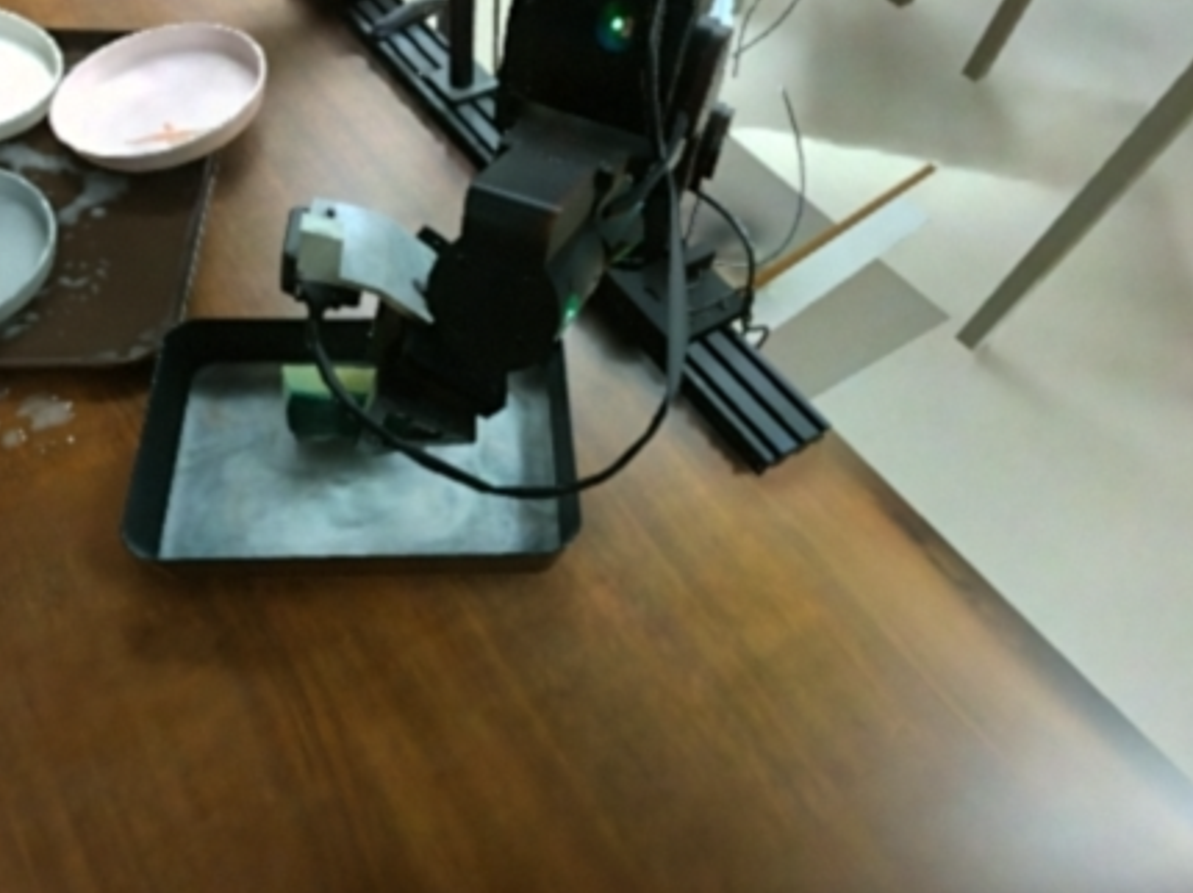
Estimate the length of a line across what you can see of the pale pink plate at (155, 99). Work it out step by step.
Actual size ≈ 18.4 cm
Edges: (56, 133), (263, 64)
Size in the image = √((263 - 56)² + (133 - 64)²) = 218 px
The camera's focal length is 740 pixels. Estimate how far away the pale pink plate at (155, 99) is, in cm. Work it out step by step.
Distance from the camera = focal length × actual size / size in the image = 740 × 18.4 / 218 = 62.5 cm
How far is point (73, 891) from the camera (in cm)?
37.9
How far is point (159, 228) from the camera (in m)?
0.594
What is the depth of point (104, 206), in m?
0.603
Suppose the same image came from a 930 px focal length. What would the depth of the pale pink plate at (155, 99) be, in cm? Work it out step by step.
Distance from the camera = focal length × actual size / size in the image = 930 × 18.4 / 218 = 78.5 cm
